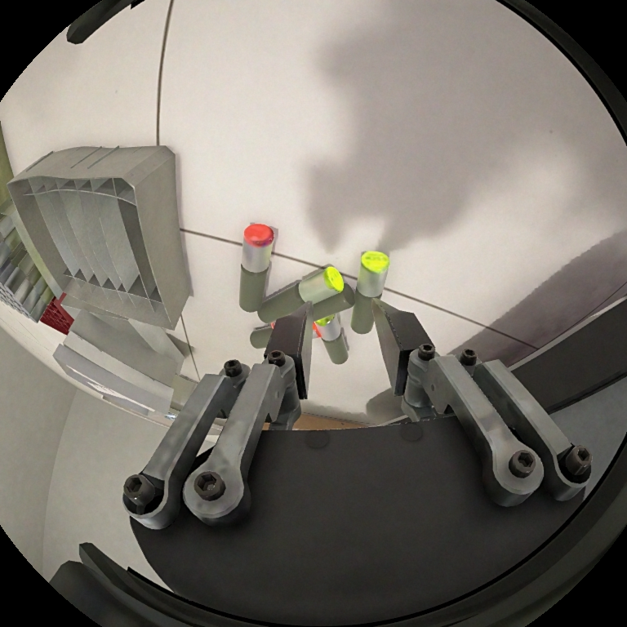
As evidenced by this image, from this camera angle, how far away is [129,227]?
0.134 meters

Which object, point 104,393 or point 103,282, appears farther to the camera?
point 104,393

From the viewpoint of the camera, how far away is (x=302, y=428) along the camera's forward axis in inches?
19.61

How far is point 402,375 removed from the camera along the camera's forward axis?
84 mm

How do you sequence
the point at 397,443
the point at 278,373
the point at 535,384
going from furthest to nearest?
the point at 535,384
the point at 278,373
the point at 397,443

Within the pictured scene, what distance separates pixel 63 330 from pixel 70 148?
1.267ft

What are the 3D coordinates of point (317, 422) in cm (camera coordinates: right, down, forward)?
(0.8, 23.5, 52.9)

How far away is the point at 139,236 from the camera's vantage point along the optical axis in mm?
149

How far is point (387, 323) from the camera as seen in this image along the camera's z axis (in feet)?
0.321

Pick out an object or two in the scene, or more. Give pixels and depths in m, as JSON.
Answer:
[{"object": "grey grid organizer tray", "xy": [76, 214], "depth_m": 0.127}, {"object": "white cardboard box", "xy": [68, 355], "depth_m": 0.200}, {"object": "vial", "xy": [373, 271], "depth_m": 0.159}]

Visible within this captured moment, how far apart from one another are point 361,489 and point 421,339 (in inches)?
2.28

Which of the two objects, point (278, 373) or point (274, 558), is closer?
point (274, 558)

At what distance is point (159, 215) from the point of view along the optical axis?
131 mm

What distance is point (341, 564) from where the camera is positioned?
2.6cm

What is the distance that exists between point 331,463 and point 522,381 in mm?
189

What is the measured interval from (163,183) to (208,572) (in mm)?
167

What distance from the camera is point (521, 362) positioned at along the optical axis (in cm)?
16.1

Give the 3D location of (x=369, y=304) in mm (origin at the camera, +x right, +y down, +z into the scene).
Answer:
(40, -6, 185)
